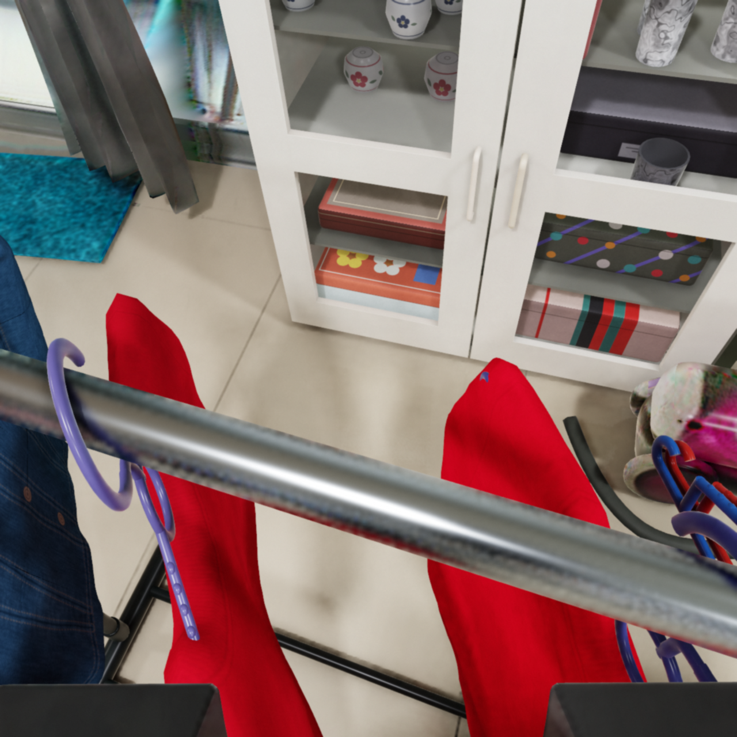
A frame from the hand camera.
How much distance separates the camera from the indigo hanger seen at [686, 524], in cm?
18.7 cm

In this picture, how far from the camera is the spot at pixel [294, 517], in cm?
118.3 cm

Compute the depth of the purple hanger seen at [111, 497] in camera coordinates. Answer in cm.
21.0 cm

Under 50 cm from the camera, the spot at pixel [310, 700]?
No

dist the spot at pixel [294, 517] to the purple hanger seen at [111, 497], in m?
1.002 m

